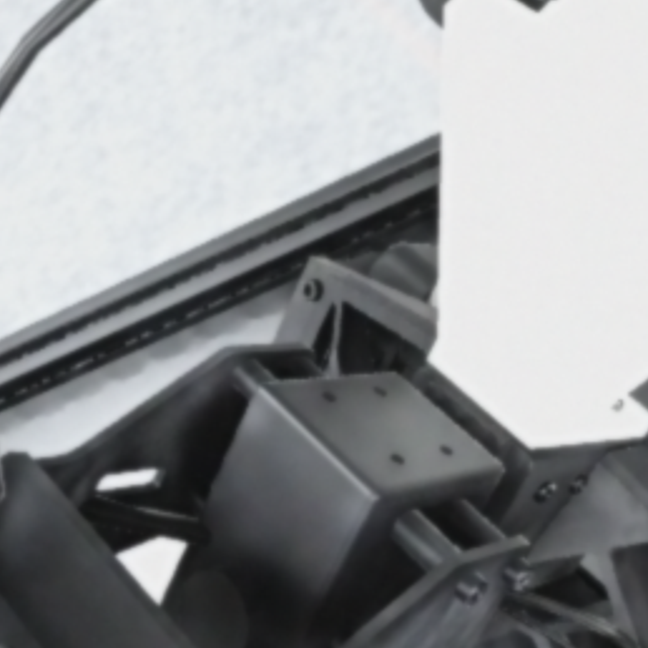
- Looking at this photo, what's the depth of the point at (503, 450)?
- ~19.6 centimeters
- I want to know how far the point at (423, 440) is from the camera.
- ~18.5 centimeters
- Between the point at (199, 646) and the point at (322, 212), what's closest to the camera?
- the point at (199, 646)
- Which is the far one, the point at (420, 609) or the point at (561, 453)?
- the point at (561, 453)
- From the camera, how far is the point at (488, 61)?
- ~18.1 centimeters
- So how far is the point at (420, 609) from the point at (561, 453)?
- ~4.9 centimeters
